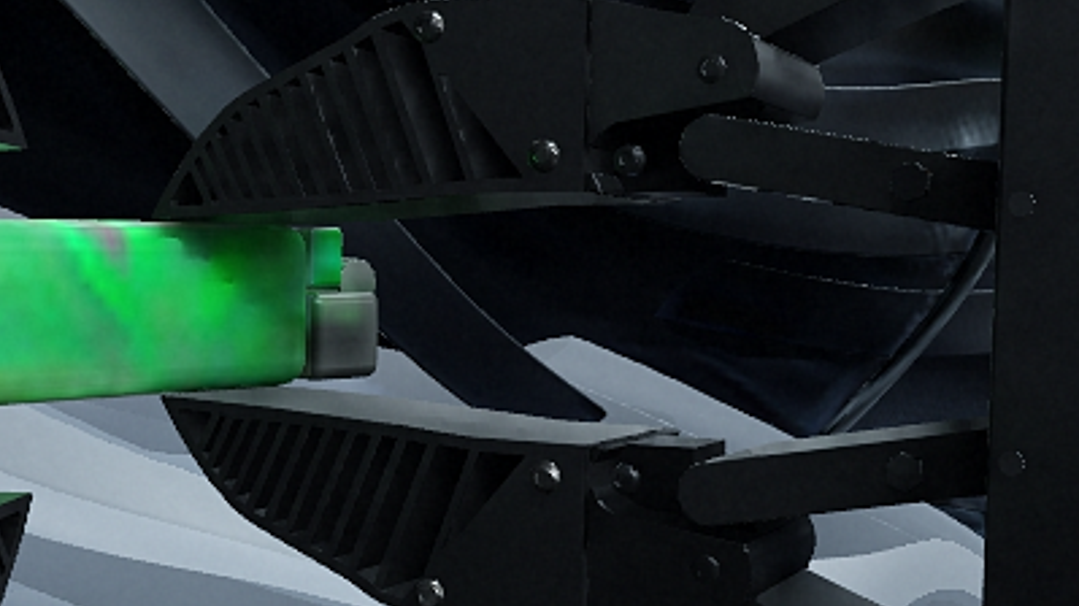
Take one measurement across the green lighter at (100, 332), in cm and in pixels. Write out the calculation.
Physical size: about 2.2 cm
Opposite edges: (100, 221), (100, 397)
Size in pixels = 397 - 221 = 176 px
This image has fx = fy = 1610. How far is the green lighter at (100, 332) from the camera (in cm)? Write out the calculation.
Distance from the camera = focal length * physical size / size in pixels = 1610 * 2.2 / 176 = 20.1 cm
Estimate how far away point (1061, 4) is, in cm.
14.8
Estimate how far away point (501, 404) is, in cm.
38.5
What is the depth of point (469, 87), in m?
0.188
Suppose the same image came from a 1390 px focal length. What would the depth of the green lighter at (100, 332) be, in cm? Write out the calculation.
Distance from the camera = focal length * physical size / size in pixels = 1390 * 2.2 / 176 = 17.4 cm
